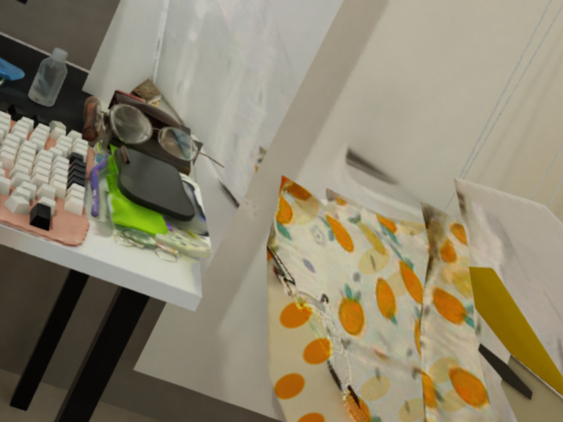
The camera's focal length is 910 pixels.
**Question:** Check whether the distance from the camera to the purple toothbrush at (96, 194) is below 40 cm.
A) No B) Yes
**Answer:** A) No

**Question:** Which is further into the scene, the glasses at (132, 119) or the black keycap at (37, 215)?
A) the black keycap B) the glasses
**Answer:** B) the glasses

**Question:** distance camera the point at (44, 213)
A) 33.5 cm B) 52.5 cm C) 82.1 cm
**Answer:** C) 82.1 cm

**Question:** Depth reading at the dark grey rounded slab at (157, 178)?
A) 54.2 cm B) 101.9 cm
**Answer:** B) 101.9 cm

**Question:** Please tell me the depth of the point at (65, 4) as seen from the camera.
A) 82.9 cm B) 139.9 cm C) 49.2 cm
**Answer:** B) 139.9 cm

**Question:** Between the point at (169, 116) and the point at (28, 383), which is at greater depth?
A) the point at (169, 116) B) the point at (28, 383)
**Answer:** B) the point at (28, 383)

